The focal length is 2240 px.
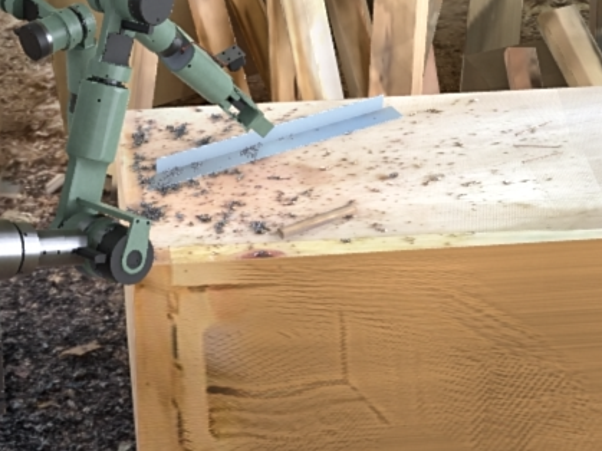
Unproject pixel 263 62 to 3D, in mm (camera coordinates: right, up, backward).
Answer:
(-64, 278, -3822)

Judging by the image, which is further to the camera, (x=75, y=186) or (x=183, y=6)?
(x=183, y=6)

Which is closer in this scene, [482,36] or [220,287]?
[220,287]

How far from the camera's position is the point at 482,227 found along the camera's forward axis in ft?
9.58

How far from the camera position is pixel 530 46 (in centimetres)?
374.0

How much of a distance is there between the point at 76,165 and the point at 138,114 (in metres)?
0.37

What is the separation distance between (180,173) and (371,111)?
0.994ft

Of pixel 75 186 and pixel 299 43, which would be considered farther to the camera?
pixel 299 43

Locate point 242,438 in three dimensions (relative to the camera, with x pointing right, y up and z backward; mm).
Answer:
(-80, -288, -3038)

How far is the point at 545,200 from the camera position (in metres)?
2.97

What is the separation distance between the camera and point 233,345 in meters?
2.94

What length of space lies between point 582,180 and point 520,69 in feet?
2.16

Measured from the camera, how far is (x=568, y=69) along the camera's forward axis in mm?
3656

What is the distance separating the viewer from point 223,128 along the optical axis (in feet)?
10.12

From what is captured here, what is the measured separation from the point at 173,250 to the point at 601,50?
3.674 feet

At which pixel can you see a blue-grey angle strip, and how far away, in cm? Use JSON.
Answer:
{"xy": [339, 124], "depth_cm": 309.9}

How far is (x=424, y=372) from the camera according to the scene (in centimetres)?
300.9

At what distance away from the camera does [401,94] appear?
3.38 m
